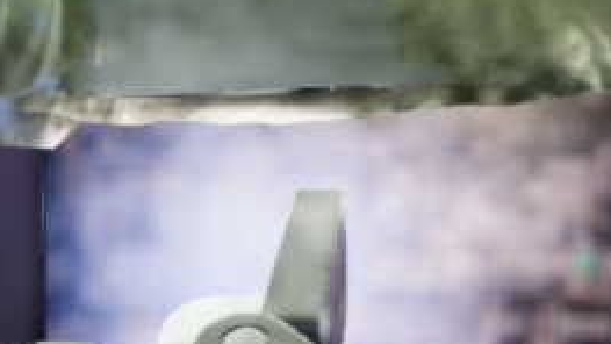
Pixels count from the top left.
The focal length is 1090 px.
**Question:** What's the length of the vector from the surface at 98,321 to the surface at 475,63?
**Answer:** ~321 millimeters.

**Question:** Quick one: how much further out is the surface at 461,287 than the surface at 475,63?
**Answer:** ~192 millimeters.

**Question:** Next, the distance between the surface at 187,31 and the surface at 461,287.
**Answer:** ~282 millimeters.

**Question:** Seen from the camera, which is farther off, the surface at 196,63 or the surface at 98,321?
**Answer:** The surface at 98,321.

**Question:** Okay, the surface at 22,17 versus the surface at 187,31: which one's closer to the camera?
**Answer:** The surface at 22,17.

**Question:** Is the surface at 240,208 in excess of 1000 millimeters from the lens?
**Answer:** No.

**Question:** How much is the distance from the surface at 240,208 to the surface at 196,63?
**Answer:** ~213 millimeters.

